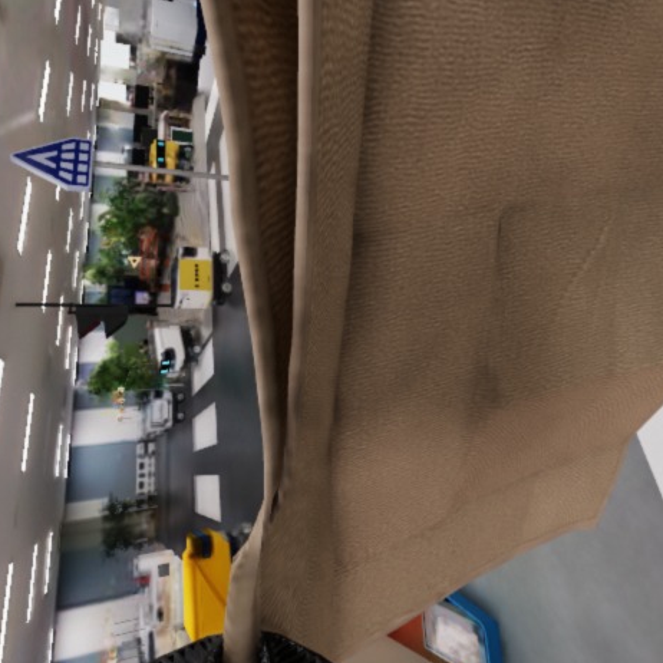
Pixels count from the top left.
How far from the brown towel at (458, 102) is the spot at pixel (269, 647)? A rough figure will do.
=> 18 cm
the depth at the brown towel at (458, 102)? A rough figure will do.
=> 16 cm
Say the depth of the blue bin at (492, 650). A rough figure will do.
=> 179 cm
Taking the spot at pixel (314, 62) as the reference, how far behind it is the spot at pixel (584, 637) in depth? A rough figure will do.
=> 146 cm
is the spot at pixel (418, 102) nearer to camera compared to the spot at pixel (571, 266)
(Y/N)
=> Y
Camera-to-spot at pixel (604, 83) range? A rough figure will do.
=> 20 cm
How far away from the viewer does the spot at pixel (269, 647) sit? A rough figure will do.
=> 13 cm
